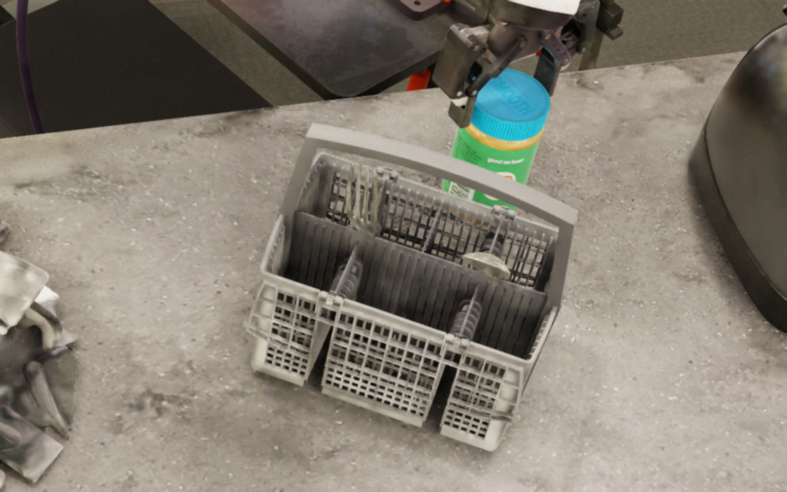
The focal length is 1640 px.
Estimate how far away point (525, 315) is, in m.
1.282
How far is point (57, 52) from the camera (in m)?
2.528
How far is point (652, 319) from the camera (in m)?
1.432
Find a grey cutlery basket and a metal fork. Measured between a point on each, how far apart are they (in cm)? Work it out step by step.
Grey cutlery basket: at (307, 250), depth ≈ 130.5 cm
Metal fork: at (368, 227), depth ≈ 124.3 cm
Offset in the image plane ≈ 5.3 cm
Depth offset = 130.5 - 124.3 = 6.2 cm
Total distance = √(offset in the image plane² + depth offset²) = √(5.3² + 6.2²) = 8.2 cm
